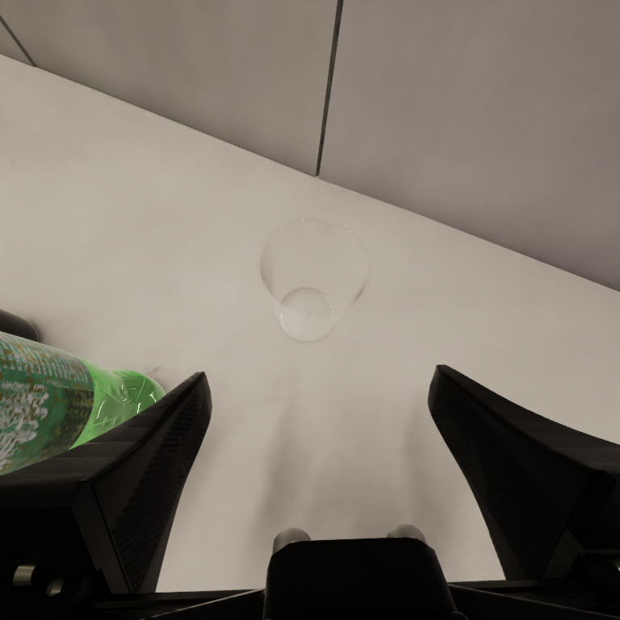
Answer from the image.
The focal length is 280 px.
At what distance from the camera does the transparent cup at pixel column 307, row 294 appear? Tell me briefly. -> Roughly 27.3 centimetres from the viewpoint.
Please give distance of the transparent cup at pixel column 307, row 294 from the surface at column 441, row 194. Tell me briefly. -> Around 17.5 centimetres, point to point.
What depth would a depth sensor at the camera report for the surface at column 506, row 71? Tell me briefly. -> 18.8 centimetres or so.
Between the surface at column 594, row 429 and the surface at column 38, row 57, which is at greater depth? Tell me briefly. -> Farther: the surface at column 38, row 57
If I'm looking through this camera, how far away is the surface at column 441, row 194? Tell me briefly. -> Looks like 28.8 centimetres.
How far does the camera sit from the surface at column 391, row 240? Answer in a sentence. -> It's 30.6 centimetres away.
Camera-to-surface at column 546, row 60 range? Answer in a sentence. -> That's 17.7 centimetres.
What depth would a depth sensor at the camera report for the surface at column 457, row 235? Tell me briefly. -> Roughly 31.5 centimetres from the viewpoint.
